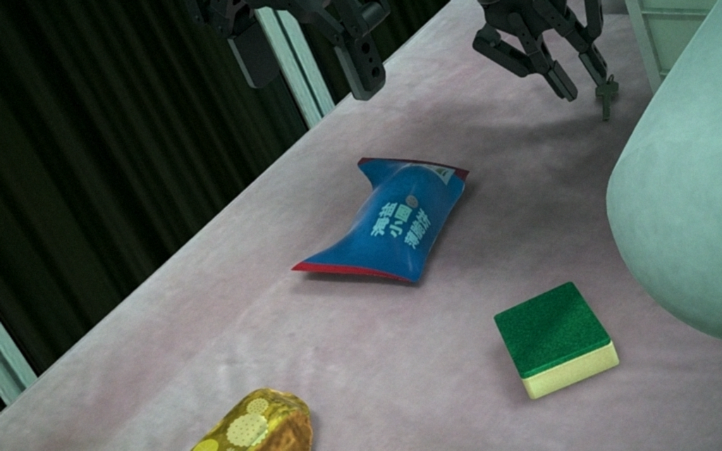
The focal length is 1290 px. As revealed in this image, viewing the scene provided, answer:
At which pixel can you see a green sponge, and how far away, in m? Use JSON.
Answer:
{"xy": [567, 346], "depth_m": 0.929}

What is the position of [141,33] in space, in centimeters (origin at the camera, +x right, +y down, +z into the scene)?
(-28.9, -25.2, 169.4)

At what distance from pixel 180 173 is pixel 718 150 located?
4.600 ft

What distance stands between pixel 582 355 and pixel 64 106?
94.2 centimetres

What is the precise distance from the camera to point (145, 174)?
5.731ft

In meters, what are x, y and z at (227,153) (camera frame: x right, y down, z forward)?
(-0.188, -0.102, 1.812)

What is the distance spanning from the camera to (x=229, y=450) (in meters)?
0.941

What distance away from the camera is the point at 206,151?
70.62 inches

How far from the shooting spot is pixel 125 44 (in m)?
1.683

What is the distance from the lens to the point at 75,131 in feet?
5.490

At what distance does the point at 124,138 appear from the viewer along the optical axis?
1.716 metres

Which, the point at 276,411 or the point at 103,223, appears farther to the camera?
the point at 103,223

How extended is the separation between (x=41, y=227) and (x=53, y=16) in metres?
0.273

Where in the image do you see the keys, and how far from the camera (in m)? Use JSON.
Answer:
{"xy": [613, 86], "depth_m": 1.237}

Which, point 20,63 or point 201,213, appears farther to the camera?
point 201,213

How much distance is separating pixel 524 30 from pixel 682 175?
0.759 metres

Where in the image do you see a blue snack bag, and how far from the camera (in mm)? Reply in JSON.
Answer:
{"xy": [410, 230], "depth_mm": 1119}

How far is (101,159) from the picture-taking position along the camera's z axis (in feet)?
5.583

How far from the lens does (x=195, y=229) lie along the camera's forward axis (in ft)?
5.942

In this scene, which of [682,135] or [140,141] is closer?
[682,135]
